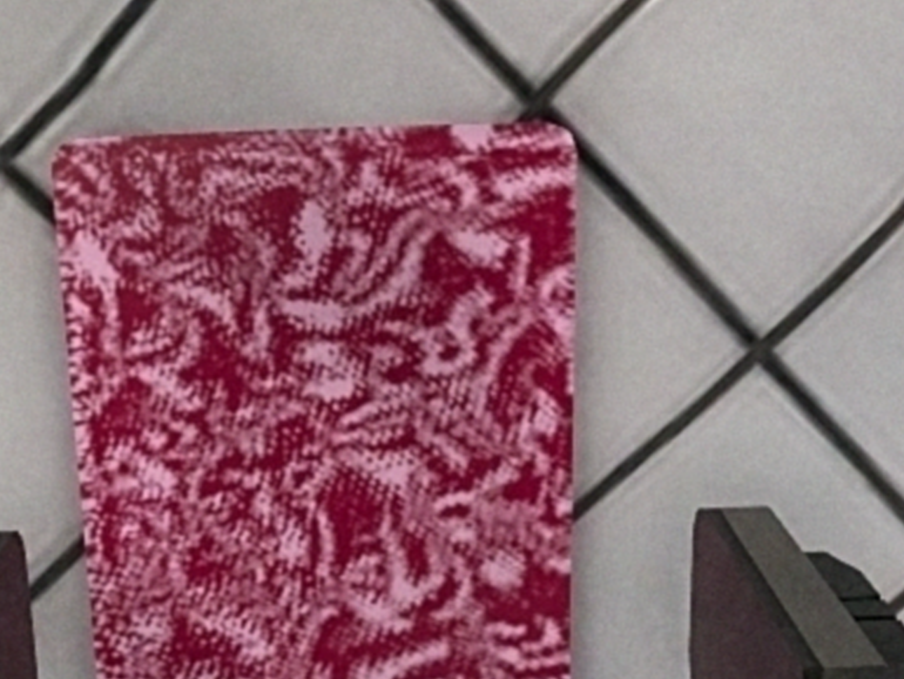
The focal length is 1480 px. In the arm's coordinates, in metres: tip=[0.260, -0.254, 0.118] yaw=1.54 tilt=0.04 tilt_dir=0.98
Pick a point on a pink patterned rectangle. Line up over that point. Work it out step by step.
Pink patterned rectangle: at (390, 543)
Spot straight below the gripper: (354, 508)
Error right in the image ≈ 0.004 m
Error up in the image ≈ -0.005 m
Image right, in the arm's axes = (cos(yaw), sin(yaw)) = (cos(1.54), sin(1.54)) = (0.031, 1.000)
Image up, in the arm's axes = (-sin(yaw), cos(yaw)) = (-1.000, 0.031)
Move = error right × image right + error up × image up = 0.004 × (0.031, 1.000) + (-0.005) × (-1.000, 0.031) = (0.005, 0.004) m
New position = tip + move = (0.260, -0.254) + (0.005, 0.004) = (0.265, -0.250) m
Length of the move = √(0.005² + 0.004²) = 0.006 m
Lined up before moving (within 0.02 m)? 0.006 < 0.02, so yes
